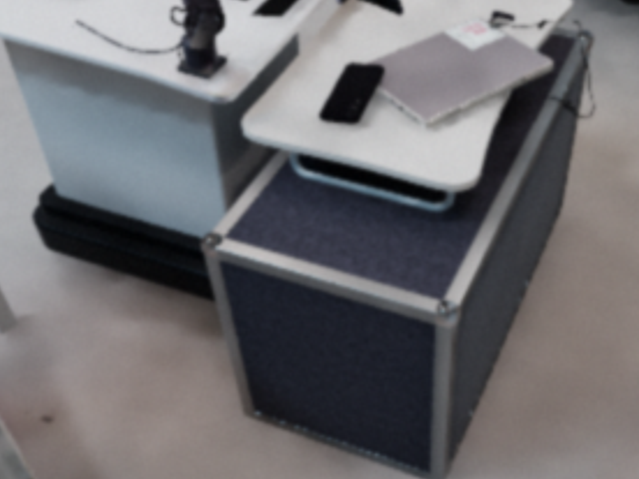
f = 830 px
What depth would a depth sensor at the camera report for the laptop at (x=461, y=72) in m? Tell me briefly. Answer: Somewhere near 1.62 meters.
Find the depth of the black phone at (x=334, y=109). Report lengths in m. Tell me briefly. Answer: Close to 1.57 meters.
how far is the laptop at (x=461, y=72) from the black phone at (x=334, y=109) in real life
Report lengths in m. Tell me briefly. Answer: Around 0.27 meters, point to point.
